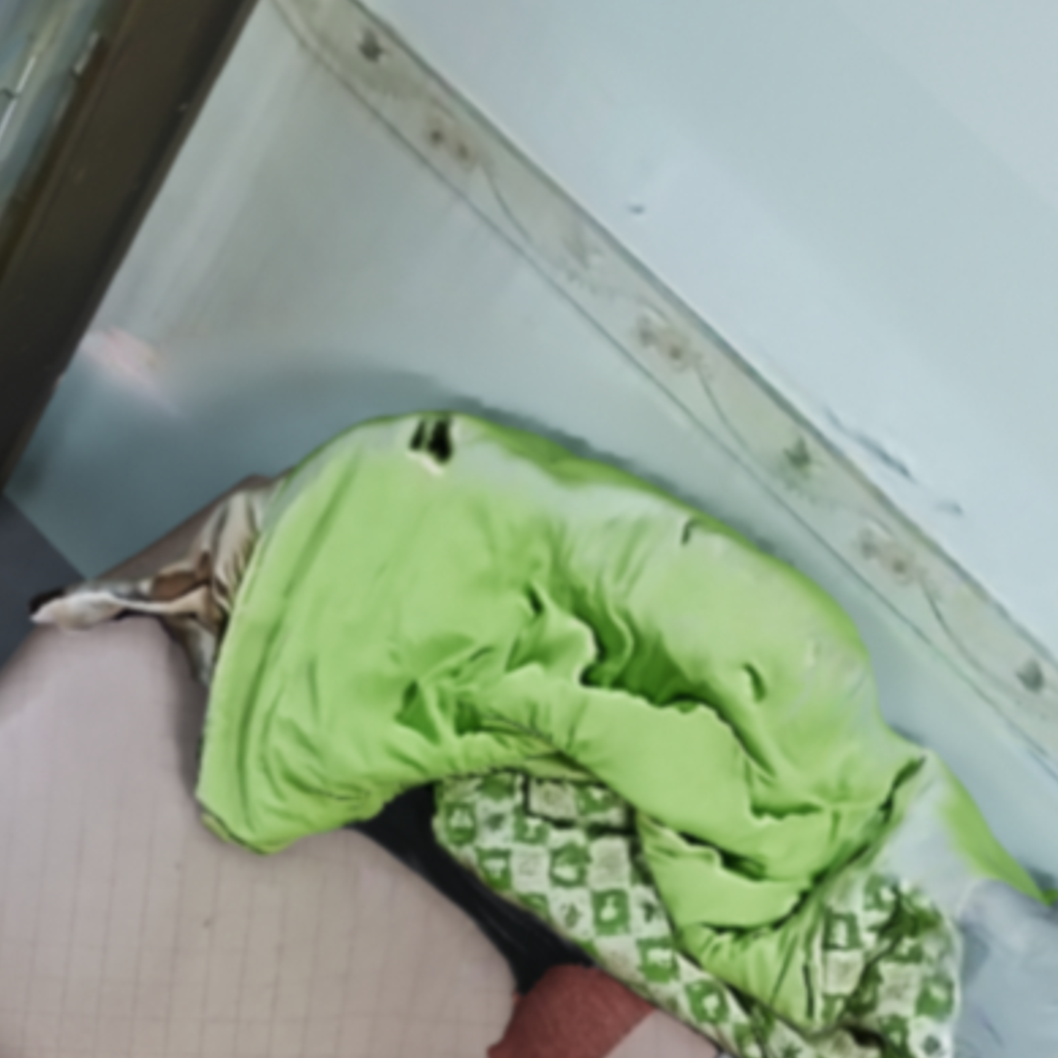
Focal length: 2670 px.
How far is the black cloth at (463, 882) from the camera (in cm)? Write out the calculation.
Actual size ≈ 23.5 cm
Edges: (382, 807), (552, 965)
Apparent size = √((552 − 382)² + (965 − 807)²) = 232 px
Depth = focal length × actual size ÷ apparent size = 2670 × 23.5 ÷ 232 = 270.5 cm
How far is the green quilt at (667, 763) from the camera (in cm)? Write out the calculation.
Actual size ≈ 77.7 cm
Edges: (242, 575), (965, 896)
Apparent size = √((965 − 242)² + (896 − 575)²) = 791 px
Depth = focal length × actual size ÷ apparent size = 2670 × 77.7 ÷ 791 = 262.3 cm
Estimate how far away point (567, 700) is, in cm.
258.1
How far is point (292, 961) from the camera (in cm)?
266.7
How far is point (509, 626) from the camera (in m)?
2.63
